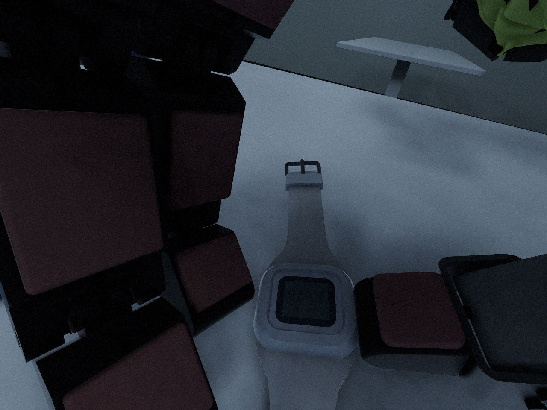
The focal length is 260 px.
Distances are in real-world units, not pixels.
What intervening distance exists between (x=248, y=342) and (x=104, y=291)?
0.070 metres

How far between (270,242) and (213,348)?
0.221 ft

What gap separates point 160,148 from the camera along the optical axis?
0.219 ft

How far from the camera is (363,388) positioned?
0.103 metres

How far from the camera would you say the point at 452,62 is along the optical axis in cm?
144.5

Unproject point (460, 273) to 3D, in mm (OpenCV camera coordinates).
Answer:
(64, 24, 88)

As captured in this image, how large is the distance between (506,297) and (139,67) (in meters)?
0.116

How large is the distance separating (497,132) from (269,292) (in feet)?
1.730

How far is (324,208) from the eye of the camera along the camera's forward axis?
0.196m

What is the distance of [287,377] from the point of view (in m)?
0.079

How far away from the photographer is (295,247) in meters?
0.114

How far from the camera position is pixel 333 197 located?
0.208 meters

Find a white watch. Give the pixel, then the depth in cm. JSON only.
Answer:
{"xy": [317, 332], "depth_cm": 8.3}

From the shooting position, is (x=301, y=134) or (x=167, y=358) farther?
(x=301, y=134)

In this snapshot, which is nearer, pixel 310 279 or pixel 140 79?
pixel 140 79

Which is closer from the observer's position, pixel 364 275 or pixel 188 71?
pixel 188 71

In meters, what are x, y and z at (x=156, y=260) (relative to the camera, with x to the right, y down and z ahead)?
(-0.030, 0.014, 0.066)

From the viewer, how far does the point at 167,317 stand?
62 mm
